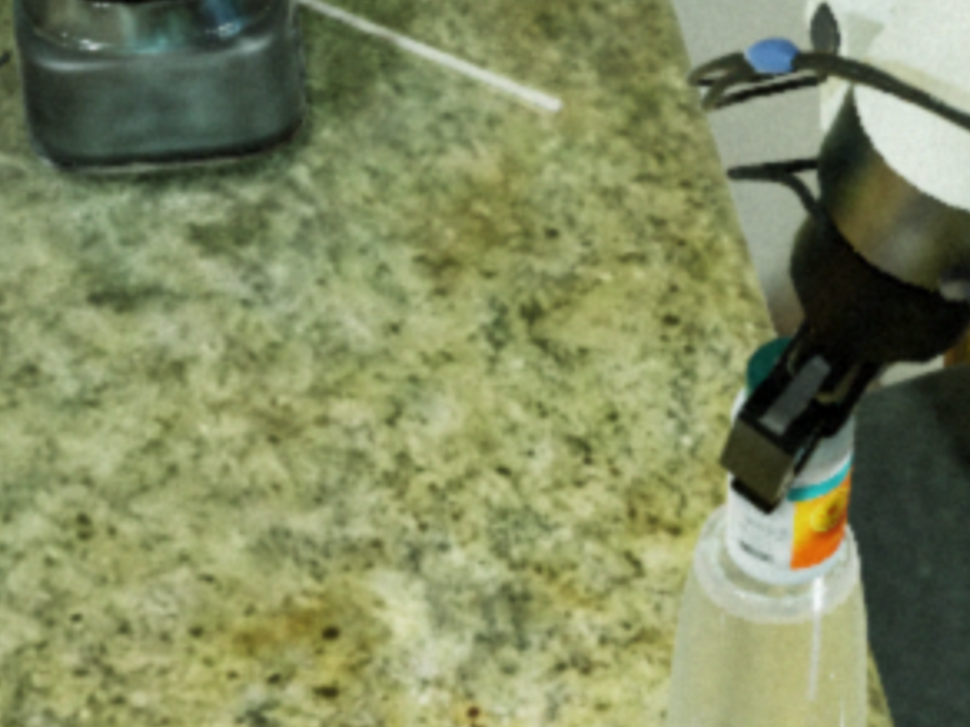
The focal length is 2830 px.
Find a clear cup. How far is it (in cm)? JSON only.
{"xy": [752, 652], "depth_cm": 120.0}
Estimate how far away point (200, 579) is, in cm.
143.4
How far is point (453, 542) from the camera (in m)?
1.454
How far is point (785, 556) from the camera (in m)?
1.166
